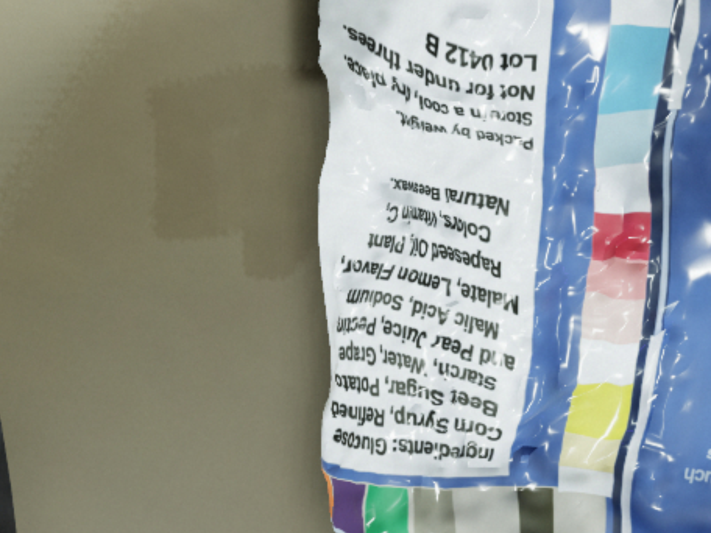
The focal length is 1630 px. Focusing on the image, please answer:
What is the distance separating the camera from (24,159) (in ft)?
0.595

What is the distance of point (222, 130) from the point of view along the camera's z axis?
17.8cm

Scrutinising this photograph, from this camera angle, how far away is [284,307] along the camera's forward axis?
18.2cm

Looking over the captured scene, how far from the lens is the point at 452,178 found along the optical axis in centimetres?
16.6

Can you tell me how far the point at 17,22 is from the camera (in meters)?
0.178

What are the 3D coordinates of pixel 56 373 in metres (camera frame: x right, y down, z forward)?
(-0.033, 0.012, 0.187)

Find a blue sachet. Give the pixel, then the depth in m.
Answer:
(505,257), 0.165 m

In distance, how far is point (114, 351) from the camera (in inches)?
7.29

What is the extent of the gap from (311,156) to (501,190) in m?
0.024

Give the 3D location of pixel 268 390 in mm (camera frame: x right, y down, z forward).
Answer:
(-10, 14, 184)

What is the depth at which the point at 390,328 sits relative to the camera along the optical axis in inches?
6.76

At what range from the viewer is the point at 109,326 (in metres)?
0.185
